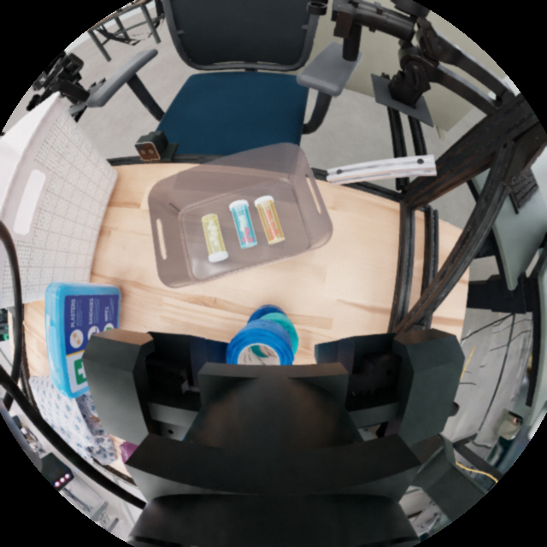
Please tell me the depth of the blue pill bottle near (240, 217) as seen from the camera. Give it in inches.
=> It's 10.6 in away.
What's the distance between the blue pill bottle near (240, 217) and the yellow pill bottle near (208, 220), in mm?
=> About 44 mm.
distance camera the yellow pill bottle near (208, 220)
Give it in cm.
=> Approximately 27.1 cm.
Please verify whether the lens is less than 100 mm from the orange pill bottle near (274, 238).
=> Nope
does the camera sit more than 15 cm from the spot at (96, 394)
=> Nope
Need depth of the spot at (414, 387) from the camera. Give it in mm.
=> Roughly 63 mm.
